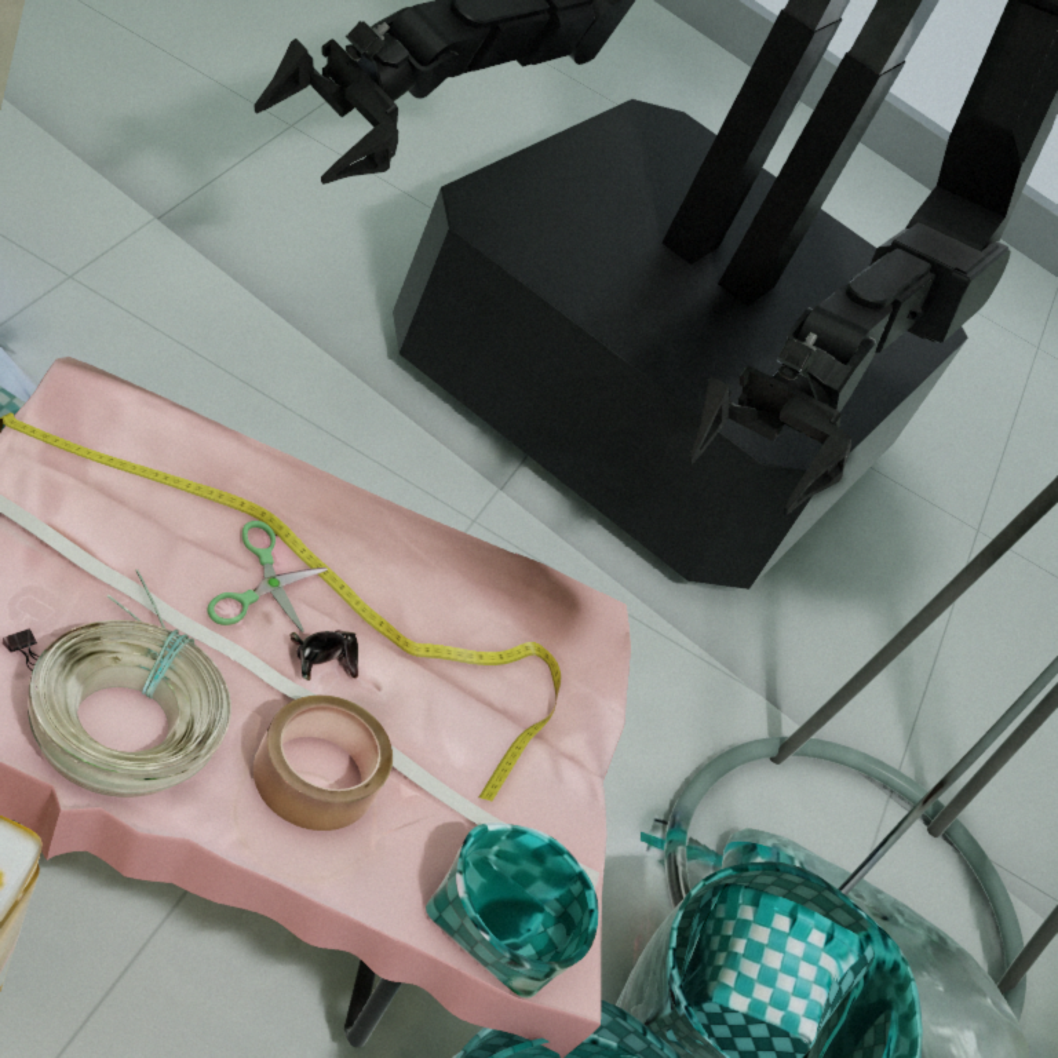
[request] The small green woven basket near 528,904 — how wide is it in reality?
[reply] Approx. 0.12 m
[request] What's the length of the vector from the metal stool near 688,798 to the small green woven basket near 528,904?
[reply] Approx. 0.55 m
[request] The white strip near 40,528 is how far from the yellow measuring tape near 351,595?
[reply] Approx. 0.27 m
